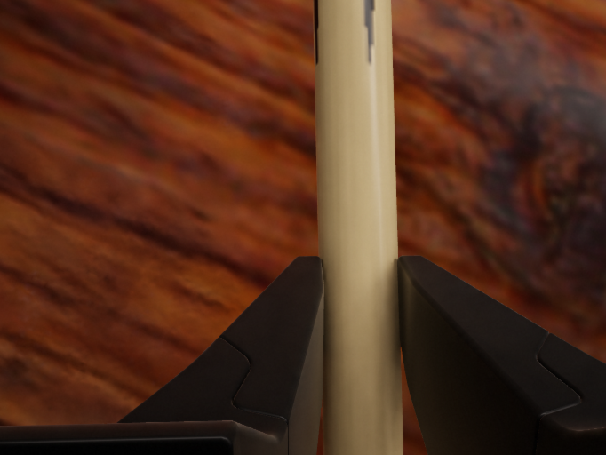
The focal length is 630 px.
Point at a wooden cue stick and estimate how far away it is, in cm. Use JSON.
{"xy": [362, 48], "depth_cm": 11.0}
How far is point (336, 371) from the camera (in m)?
0.100
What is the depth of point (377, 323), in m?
0.100
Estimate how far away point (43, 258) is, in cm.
17.7
